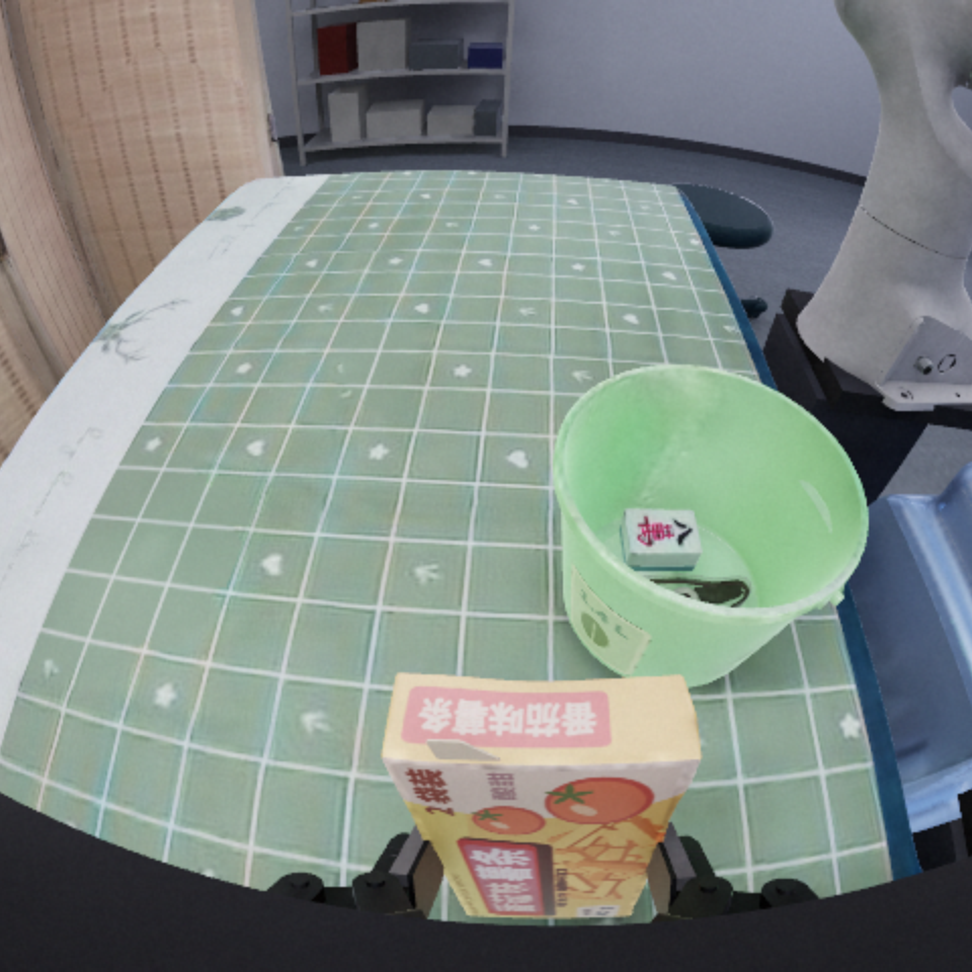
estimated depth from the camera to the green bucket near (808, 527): 28.9 centimetres
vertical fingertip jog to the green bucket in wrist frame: up by 10.6 centimetres
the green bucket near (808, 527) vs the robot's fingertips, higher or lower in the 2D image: higher
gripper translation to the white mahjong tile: right by 5.2 centimetres, up by 10.4 centimetres, forward by 16.6 centimetres
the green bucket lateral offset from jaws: right by 13.8 centimetres
